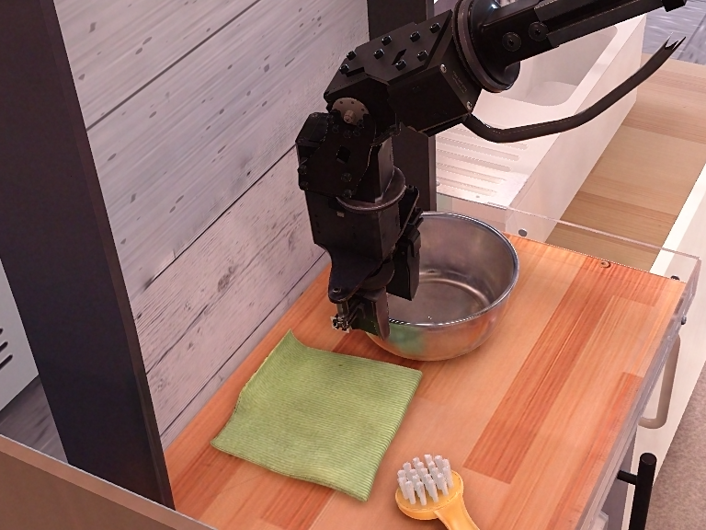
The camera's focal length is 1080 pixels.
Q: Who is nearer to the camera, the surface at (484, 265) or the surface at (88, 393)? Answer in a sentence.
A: In the comparison between the surface at (484, 265) and the surface at (88, 393), the closer to the camera is the surface at (88, 393).
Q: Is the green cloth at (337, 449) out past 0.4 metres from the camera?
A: Yep.
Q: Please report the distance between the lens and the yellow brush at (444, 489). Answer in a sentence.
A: The yellow brush at (444, 489) has a depth from the camera of 0.595 metres.
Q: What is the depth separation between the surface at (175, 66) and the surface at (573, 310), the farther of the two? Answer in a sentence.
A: Relative to the surface at (175, 66), the surface at (573, 310) is further back by 0.169 metres.
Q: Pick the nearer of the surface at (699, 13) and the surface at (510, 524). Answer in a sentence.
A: Of the surface at (510, 524) and the surface at (699, 13), the one nearer the lens is the surface at (510, 524).
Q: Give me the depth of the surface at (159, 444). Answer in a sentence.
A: The surface at (159, 444) has a depth from the camera of 0.565 metres.
